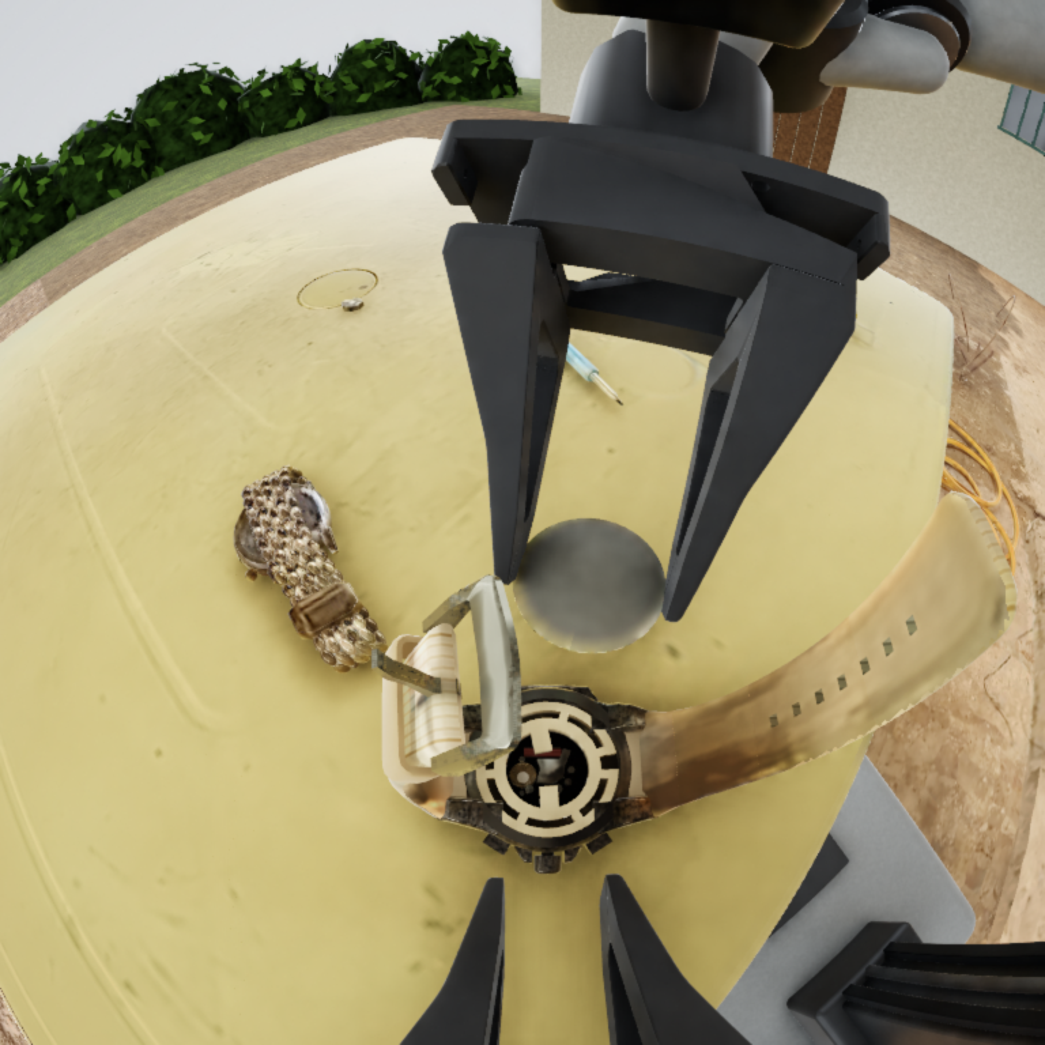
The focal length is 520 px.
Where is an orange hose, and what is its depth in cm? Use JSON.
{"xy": [988, 513], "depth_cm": 100.6}
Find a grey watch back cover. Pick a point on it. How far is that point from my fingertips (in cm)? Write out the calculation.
Where the fingertips would meet: at (553, 888), depth ≈ 9.4 cm
Grey watch back cover: at (617, 599), depth ≈ 12.5 cm
Forward = object depth − fingertip depth = 12.5 − 9.4 = 3.1 cm
Right of the fingertips ≈ 1.6 cm
Down from the fingertips ≈ -6.1 cm
Straight-line distance = √(forward² + right² + down²) = √(3.1² + 1.6² + (-6.1)²) = 7.0 cm
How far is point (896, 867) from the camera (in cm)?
46.1
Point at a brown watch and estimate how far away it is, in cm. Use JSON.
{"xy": [279, 549], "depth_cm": 15.5}
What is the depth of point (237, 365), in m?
0.24
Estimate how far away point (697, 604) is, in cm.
15.8
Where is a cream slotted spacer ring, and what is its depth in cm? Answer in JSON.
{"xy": [525, 813], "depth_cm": 11.2}
